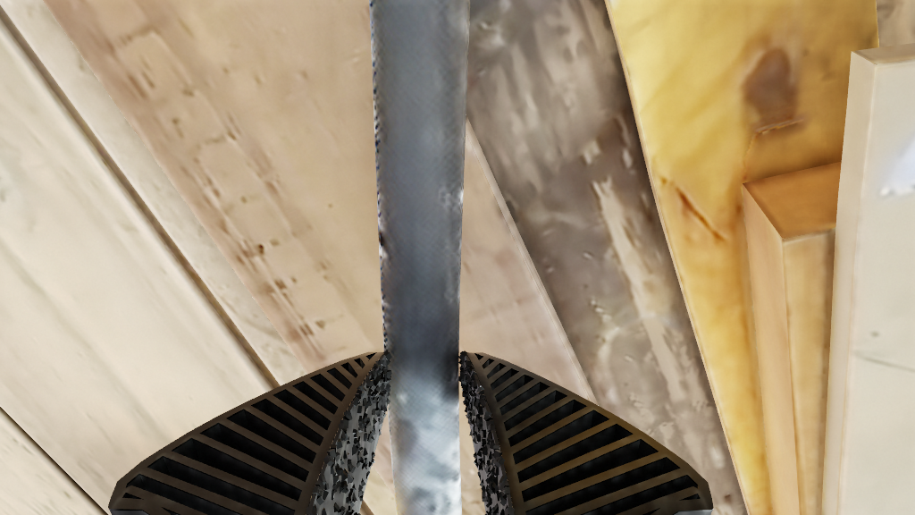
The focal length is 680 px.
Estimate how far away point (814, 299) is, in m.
0.168
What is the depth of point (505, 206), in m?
0.206
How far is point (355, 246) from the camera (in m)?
0.198
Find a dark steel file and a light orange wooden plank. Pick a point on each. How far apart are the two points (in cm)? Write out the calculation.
Dark steel file: at (430, 71), depth ≈ 10.0 cm
Light orange wooden plank: at (791, 420), depth ≈ 19.1 cm
Gap across the image ≈ 12.2 cm
Depth gap = 19.1 - 10.0 = 9.1 cm
Straight-line distance = √(gap across the image² + depth gap²) = √(12.2² + 9.1²) = 15.2 cm
